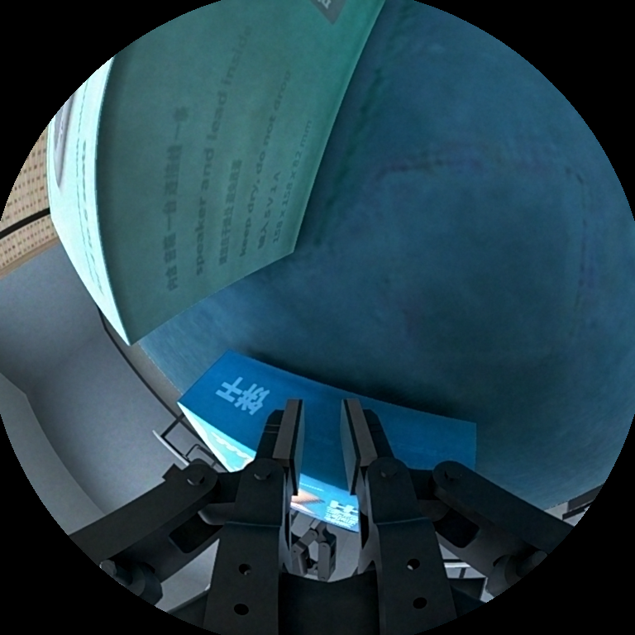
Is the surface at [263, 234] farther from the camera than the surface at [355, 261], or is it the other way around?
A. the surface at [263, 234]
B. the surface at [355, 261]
B
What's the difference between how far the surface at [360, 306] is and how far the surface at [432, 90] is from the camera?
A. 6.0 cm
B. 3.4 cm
A
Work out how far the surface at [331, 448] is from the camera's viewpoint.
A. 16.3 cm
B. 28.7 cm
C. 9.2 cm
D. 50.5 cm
C
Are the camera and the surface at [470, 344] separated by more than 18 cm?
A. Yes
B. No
B
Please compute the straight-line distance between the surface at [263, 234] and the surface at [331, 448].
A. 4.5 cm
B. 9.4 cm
B
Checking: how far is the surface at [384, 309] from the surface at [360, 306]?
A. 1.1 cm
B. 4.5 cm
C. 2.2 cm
A
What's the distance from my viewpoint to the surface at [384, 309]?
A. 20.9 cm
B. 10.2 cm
B
